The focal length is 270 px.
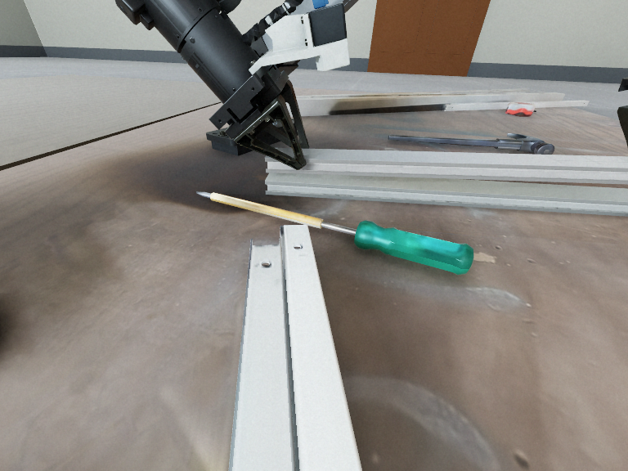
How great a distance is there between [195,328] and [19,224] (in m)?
0.238

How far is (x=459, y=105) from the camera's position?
0.907 m

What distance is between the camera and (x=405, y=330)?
0.580ft

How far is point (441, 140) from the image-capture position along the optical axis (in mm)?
540

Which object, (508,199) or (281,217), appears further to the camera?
(508,199)

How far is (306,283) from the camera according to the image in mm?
145

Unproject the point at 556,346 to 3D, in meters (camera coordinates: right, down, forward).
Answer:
(0.150, 0.069, 0.174)

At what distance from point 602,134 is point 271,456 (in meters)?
0.996

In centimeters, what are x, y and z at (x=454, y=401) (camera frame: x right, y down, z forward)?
(7.1, 8.6, 14.2)

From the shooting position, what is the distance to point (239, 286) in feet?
0.656

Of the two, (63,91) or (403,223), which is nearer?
(403,223)

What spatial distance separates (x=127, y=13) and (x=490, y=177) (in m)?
0.381

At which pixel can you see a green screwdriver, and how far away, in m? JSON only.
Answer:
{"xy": [425, 255], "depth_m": 0.218}

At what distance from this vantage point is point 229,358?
15.3 cm

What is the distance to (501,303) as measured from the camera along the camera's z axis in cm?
20.2

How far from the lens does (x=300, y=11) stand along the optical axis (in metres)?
0.364

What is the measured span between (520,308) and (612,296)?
0.081 m

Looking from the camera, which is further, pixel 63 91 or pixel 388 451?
pixel 63 91

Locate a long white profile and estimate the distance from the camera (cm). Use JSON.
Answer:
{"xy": [268, 356], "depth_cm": 10.9}
